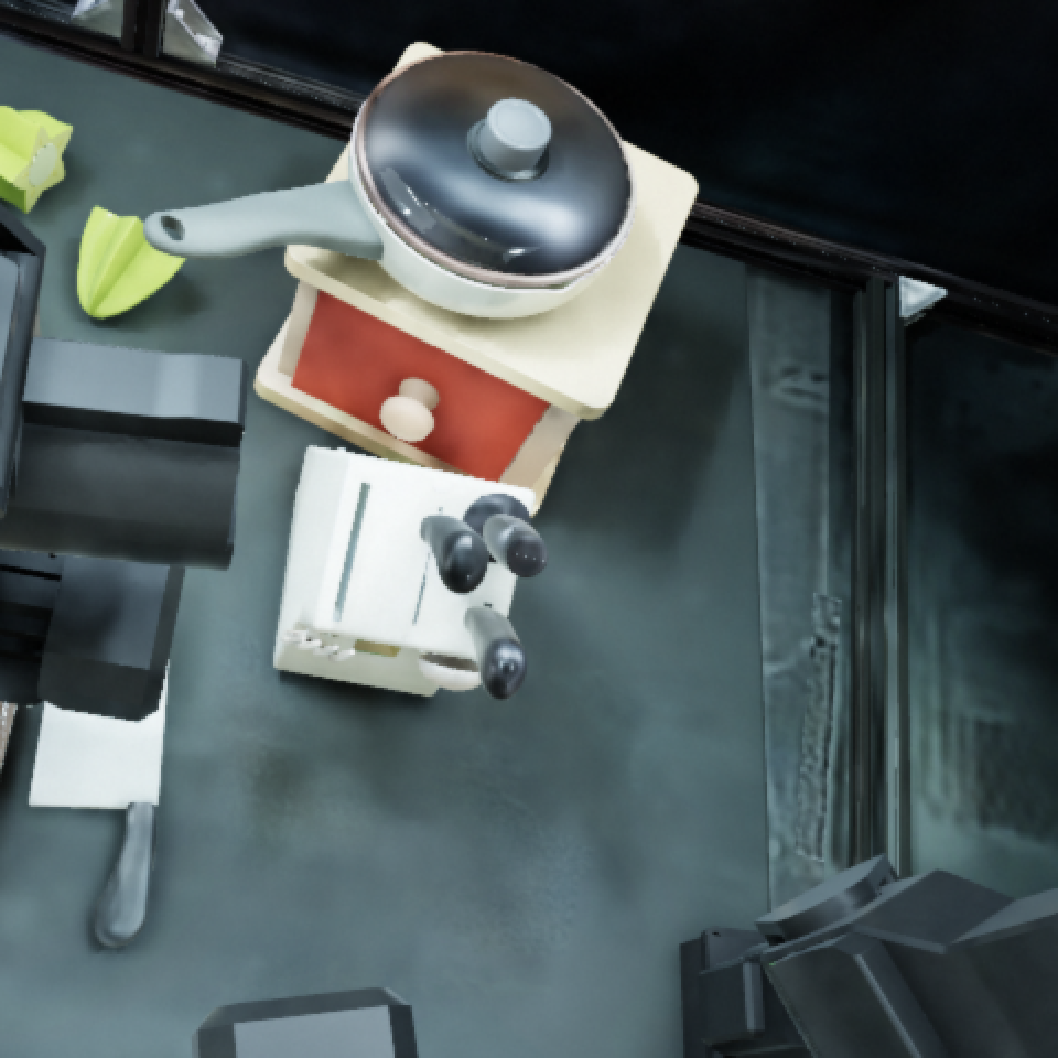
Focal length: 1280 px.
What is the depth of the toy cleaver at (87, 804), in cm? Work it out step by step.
Real size ≈ 5.2 cm
Endpoints: (28, 801), (156, 809)
Size in the image = √((156 − 28)² + (809 − 801)²) = 128 px
Depth = focal length × real size / size in the image = 1280 × 5.2 / 128 = 52.0 cm
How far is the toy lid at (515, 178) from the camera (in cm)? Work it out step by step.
Real size ≈ 11.7 cm
Endpoints: (365, 103), (625, 234)
Size in the image = √((625 − 365)² + (234 − 103)²) = 291 px
Depth = focal length × real size / size in the image = 1280 × 11.7 / 291 = 51.5 cm
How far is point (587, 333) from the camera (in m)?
0.542
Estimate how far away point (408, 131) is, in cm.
50.5
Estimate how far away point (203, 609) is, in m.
0.568
